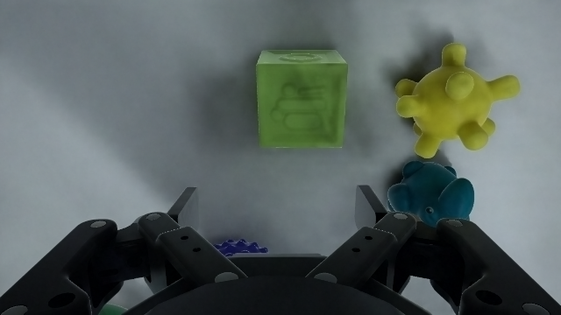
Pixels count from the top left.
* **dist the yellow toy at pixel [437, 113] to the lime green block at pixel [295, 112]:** 9 cm
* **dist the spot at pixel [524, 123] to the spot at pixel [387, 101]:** 11 cm
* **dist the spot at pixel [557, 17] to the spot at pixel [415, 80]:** 10 cm
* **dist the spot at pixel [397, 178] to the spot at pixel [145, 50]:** 22 cm
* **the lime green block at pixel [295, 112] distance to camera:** 23 cm
